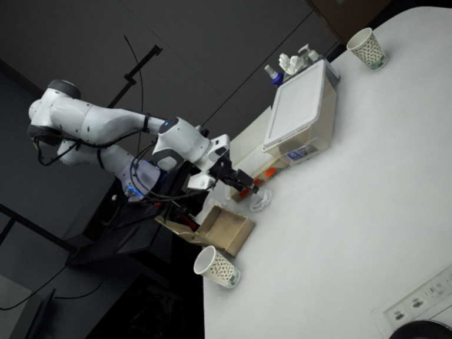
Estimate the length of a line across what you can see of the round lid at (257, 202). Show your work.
True size ≈ 9.0 cm
Edge pixels: (251, 210), (268, 189)
Size in the image = √((268 − 251)² + (210 − 189)²) = 27 px
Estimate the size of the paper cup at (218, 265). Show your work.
True size ≈ 13.2 cm
Edge pixels: (197, 256), (240, 276)
Size in the image = √((240 − 197)² + (276 − 256)²) = 47 px
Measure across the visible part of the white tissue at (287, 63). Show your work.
True size ≈ 7.1 cm
Edge pixels: (280, 62), (299, 66)
Size in the image = √((299 − 280)² + (66 − 62)²) = 19 px
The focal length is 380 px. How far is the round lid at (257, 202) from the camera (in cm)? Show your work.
Depth = focal length × true size ÷ size in the image = 380 × 9.0 ÷ 27 = 126.7 cm
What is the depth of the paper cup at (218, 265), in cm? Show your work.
Depth = focal length × true size ÷ size in the image = 380 × 13.2 ÷ 47 = 106.7 cm
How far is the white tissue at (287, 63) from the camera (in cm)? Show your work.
Depth = focal length × true size ÷ size in the image = 380 × 7.1 ÷ 19 = 142.0 cm
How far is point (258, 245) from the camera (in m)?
1.101
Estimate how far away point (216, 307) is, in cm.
107.0
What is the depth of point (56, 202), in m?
2.440
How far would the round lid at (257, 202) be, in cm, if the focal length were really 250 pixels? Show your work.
Depth = focal length × true size ÷ size in the image = 250 × 9.0 ÷ 27 = 83.3 cm
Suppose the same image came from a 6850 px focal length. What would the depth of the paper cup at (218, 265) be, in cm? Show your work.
Depth = focal length × true size ÷ size in the image = 6850 × 13.2 ÷ 47 = 1923.8 cm
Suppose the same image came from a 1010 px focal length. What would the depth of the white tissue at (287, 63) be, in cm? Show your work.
Depth = focal length × true size ÷ size in the image = 1010 × 7.1 ÷ 19 = 377.4 cm
